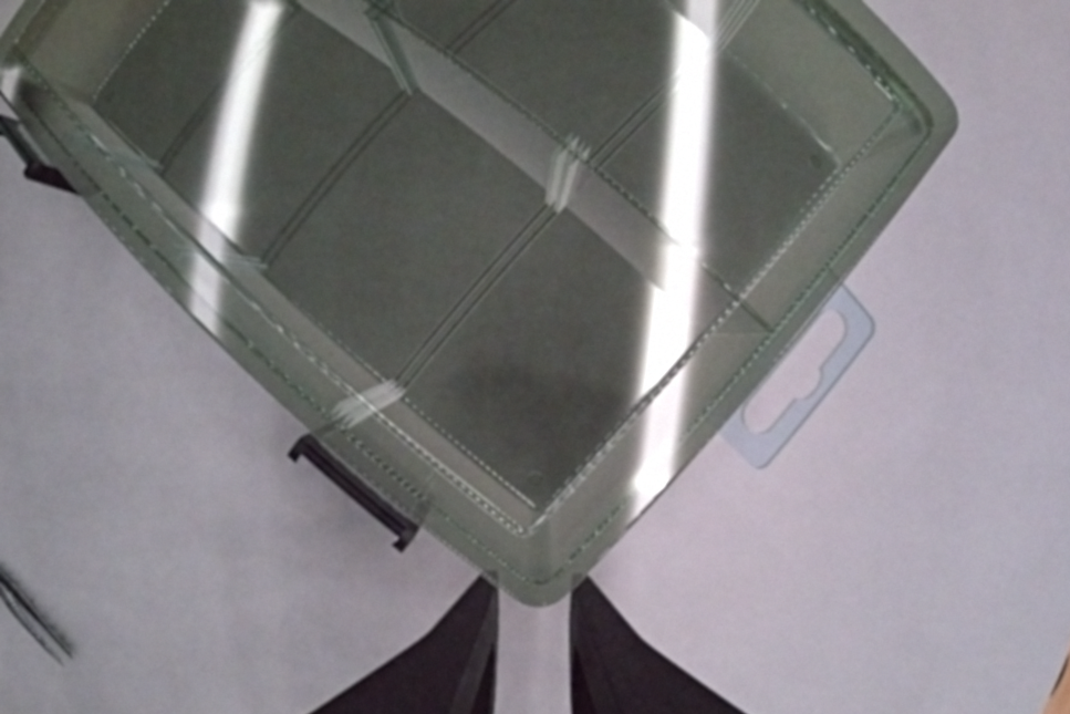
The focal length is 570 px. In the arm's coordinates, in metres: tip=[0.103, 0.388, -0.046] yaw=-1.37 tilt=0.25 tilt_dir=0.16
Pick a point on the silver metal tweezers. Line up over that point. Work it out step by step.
Silver metal tweezers: pixel (29, 607)
Where the gripper would land: (533, 538)
Error right in the picture ≈ -0.194 m
Error up in the picture ≈ -0.047 m
Picture right, in the arm's axes = (cos(yaw), sin(yaw)) = (cos(-1.37), sin(-1.37)) = (0.199, -0.980)
Picture up, in the arm's axes = (-sin(yaw), cos(yaw)) = (0.980, 0.199)
Move = error right · picture right + error up · picture up = -0.194 · (0.199, -0.980) + (-0.047) · (0.980, 0.199) = (-0.085, 0.181) m
New position = tip + move = (0.103, 0.388) + (-0.085, 0.181) = (0.018, 0.569) m
Distance to move = √((-0.085)² + 0.181²) = 0.200 m
Lined up already (within 0.02 m)? 0.200 ≥ 0.02, so no
